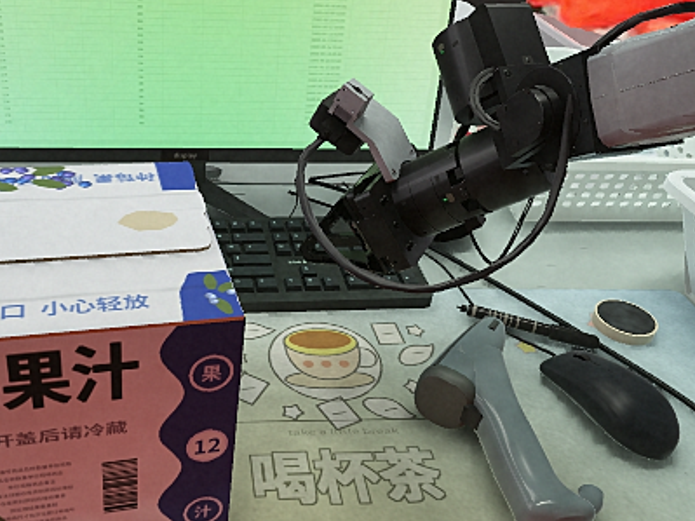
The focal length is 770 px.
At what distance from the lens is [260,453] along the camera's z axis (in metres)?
0.58

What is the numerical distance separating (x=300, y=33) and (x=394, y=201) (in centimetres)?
28.5

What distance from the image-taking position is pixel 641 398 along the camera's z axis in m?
0.65

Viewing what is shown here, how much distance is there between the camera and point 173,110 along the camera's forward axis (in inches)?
29.97

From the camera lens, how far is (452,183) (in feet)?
1.76

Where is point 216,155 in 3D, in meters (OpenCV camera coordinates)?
(-0.138, -0.110, 0.796)

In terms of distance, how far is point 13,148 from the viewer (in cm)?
73.8

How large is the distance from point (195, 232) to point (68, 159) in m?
0.35

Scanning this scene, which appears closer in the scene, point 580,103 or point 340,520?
point 580,103

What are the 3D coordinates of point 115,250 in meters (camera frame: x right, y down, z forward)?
(-0.137, -0.006, 0.442)

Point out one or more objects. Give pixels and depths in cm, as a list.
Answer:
- grey barcode scanner (455, 382): 60.9 cm
- black pen (511, 319): 75.3 cm
- black computer mouse (655, 429): 63.3 cm

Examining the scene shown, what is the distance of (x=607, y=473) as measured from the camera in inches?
24.57

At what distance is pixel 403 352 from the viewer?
0.71 metres

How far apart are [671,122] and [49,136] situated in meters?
0.58

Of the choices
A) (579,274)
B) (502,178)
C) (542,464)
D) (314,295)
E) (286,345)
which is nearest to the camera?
(502,178)

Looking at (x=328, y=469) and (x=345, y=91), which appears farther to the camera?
(x=328, y=469)

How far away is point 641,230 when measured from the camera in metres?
0.98

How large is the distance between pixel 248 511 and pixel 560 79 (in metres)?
0.35
